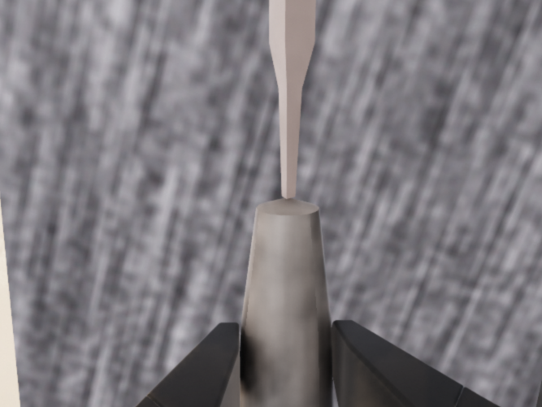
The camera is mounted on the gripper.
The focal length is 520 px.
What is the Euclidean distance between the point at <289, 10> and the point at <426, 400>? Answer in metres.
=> 0.063 m
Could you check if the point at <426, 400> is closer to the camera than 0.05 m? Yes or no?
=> no
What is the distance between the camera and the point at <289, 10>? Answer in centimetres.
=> 8.7 cm
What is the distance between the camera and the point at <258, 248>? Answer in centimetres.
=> 9.6 cm
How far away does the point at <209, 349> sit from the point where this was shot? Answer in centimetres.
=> 8.9 cm
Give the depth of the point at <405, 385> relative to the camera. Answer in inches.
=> 3.0 in
